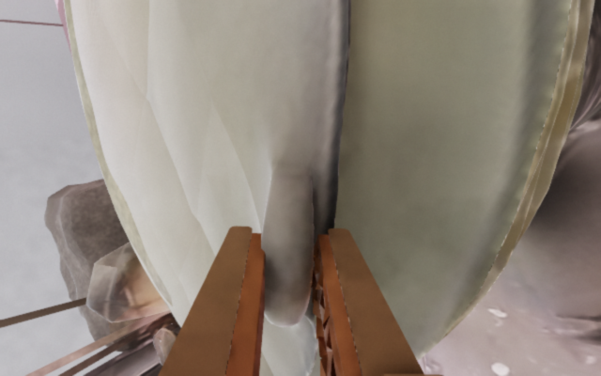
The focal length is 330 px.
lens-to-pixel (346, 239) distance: 2.5 inches
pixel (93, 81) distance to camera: 11.8 inches
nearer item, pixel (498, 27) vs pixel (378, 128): Pixel (498, 27)
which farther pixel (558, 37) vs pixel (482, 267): Pixel (482, 267)
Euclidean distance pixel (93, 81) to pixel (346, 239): 12.8 inches
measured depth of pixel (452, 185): 3.8 inches
